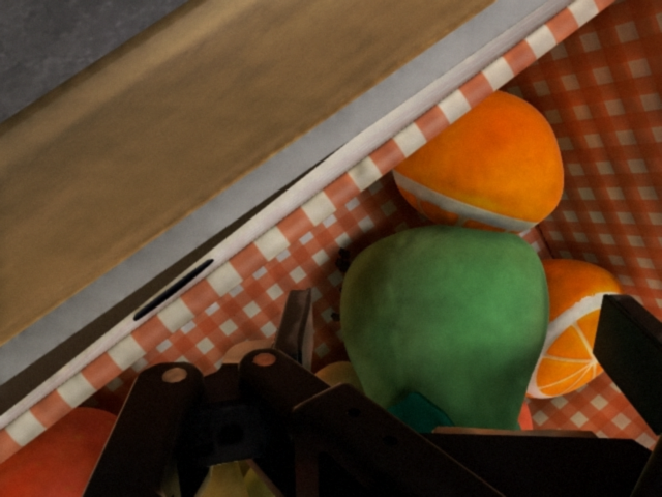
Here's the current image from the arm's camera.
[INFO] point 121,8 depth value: 0.777 m
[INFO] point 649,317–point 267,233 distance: 0.106 m
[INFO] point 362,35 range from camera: 0.061 m
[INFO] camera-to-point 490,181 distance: 0.145 m
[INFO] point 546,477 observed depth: 0.086 m
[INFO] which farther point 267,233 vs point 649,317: Point 649,317
